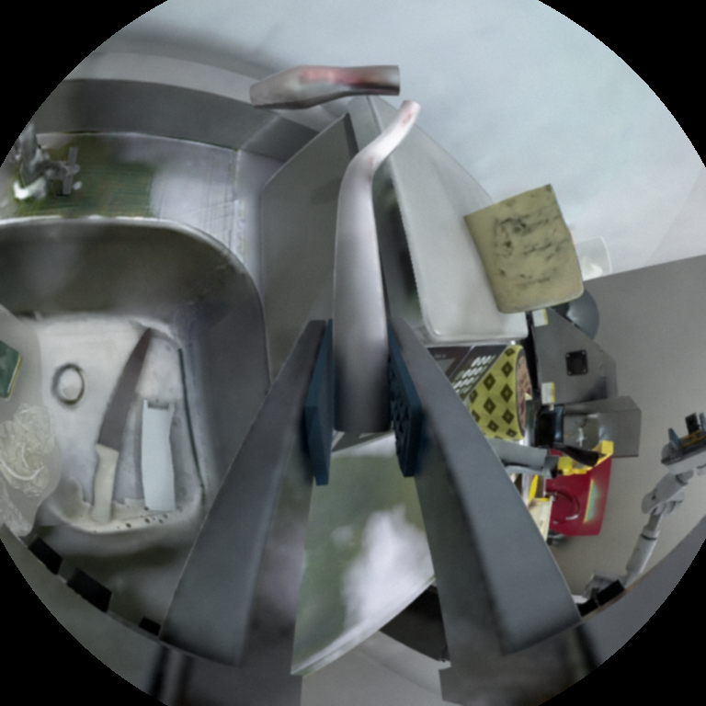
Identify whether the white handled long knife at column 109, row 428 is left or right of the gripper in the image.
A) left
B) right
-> A)
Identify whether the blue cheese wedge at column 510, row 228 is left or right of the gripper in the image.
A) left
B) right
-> B)
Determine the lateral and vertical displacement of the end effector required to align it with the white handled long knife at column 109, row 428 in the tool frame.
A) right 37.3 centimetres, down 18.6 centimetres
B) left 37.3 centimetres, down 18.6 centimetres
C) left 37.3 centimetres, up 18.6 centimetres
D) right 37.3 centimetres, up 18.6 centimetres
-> B)
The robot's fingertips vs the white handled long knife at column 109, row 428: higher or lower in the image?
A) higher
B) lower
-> A)
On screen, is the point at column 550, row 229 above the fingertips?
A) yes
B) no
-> A)
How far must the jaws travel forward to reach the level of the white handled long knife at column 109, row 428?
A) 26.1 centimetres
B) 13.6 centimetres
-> B)
